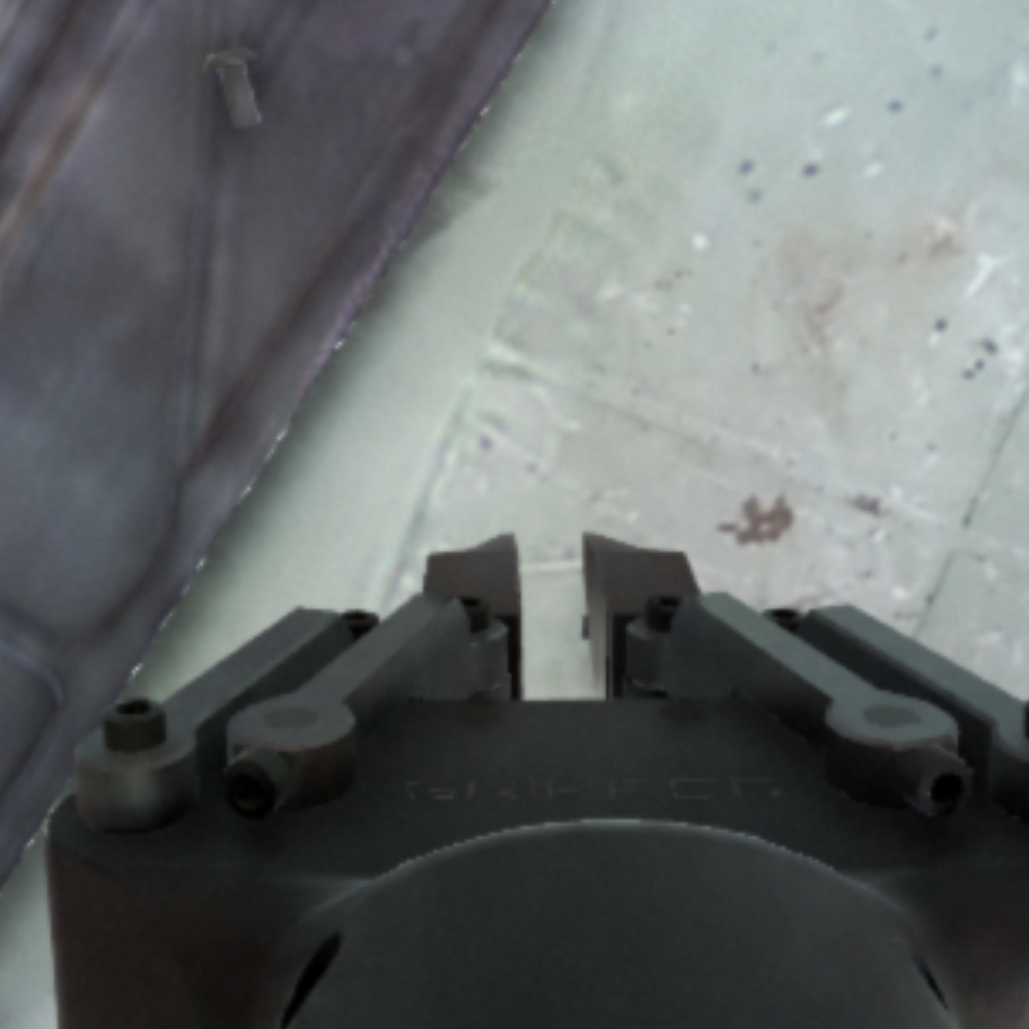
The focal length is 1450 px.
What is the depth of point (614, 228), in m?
0.262
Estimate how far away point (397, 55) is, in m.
0.254
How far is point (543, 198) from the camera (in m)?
0.261
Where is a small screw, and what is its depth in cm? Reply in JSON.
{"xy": [245, 99], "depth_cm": 25.0}
